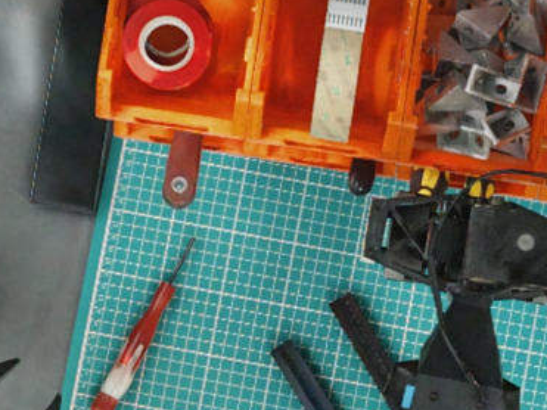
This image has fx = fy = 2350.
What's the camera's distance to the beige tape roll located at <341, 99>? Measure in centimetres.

The beige tape roll located at <341, 99> appears at a camera distance of 157 cm.

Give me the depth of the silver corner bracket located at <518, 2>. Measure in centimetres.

The silver corner bracket located at <518, 2> is at a depth of 165 cm.

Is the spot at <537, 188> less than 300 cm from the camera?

yep

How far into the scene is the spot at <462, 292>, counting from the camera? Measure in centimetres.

Measured from the camera, the spot at <462, 292> is 155 cm away.

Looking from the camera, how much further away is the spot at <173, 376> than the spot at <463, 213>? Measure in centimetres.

Along the optical axis, the spot at <173, 376> is offset behind the spot at <463, 213> by 29 cm.

